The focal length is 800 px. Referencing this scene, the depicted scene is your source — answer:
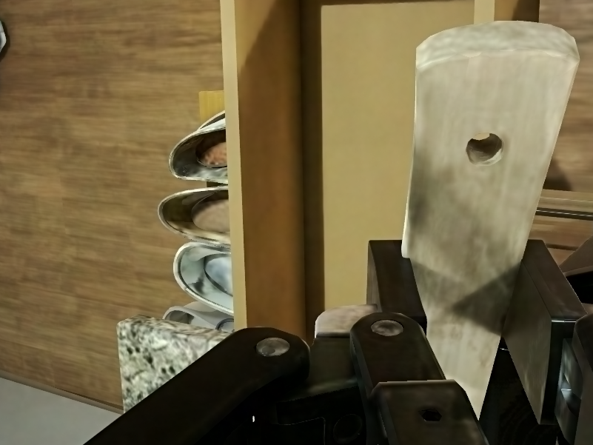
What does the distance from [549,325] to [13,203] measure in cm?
193.1

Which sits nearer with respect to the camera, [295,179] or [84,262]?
[295,179]

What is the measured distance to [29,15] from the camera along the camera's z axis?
177.2cm

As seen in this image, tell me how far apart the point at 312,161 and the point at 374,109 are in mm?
64

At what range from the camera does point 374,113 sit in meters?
0.55

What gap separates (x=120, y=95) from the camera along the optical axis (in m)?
1.68

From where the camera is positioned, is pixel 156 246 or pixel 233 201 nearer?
pixel 233 201

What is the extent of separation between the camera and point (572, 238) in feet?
2.79

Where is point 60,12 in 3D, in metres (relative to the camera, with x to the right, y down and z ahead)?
(-0.495, -0.439, 1.721)

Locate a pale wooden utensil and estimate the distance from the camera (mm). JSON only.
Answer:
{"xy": [490, 206], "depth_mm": 148}

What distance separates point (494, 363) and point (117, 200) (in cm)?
147.8

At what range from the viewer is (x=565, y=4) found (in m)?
1.17

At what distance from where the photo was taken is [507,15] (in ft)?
1.44

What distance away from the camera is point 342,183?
579mm

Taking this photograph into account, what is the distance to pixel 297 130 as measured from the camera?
585mm

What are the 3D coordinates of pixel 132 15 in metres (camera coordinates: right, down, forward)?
(-0.323, -0.409, 1.616)

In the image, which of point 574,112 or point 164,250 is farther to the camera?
point 164,250

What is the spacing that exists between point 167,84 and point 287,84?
3.540ft
